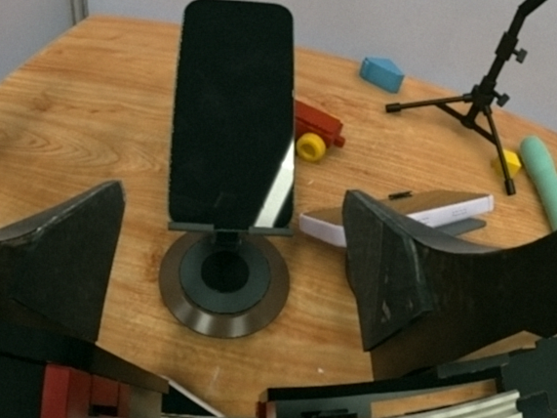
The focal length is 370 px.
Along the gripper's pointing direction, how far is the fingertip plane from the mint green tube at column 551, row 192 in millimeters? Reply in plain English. Around 103 mm to go.
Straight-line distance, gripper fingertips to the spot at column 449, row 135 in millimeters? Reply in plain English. 398 mm.
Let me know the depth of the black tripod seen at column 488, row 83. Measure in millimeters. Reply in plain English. Looks like 376 mm.
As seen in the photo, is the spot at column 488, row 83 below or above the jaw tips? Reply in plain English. The spot at column 488, row 83 appears above the jaw tips in the photo.
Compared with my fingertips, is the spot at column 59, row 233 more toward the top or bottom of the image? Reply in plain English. The spot at column 59, row 233 is nearer the bottom of the image than the fingertips.
